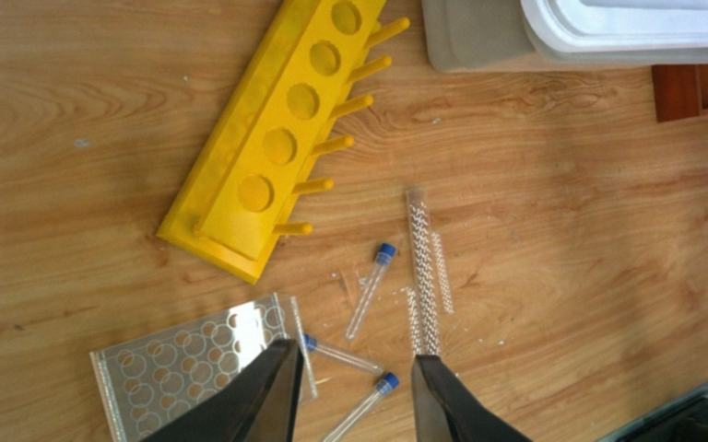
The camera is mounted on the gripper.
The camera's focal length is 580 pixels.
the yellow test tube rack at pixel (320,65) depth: 44.6 centimeters
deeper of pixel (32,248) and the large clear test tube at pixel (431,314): The large clear test tube at pixel (431,314)
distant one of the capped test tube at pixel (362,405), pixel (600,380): Pixel (600,380)
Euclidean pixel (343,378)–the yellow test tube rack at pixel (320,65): 24.7 centimeters
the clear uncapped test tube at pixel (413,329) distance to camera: 49.1 centimeters
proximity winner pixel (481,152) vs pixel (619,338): Pixel (481,152)
